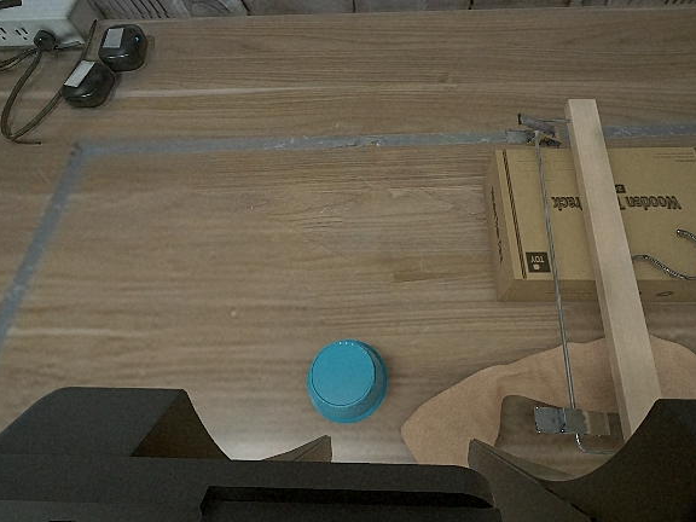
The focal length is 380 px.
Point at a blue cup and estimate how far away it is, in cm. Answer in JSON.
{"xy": [348, 395], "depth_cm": 30.9}
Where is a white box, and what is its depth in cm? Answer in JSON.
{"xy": [25, 16], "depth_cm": 54.2}
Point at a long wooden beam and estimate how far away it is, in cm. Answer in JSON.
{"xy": [630, 346], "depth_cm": 28.8}
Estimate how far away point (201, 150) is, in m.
0.479
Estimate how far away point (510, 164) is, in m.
0.378
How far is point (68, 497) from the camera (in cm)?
3.7
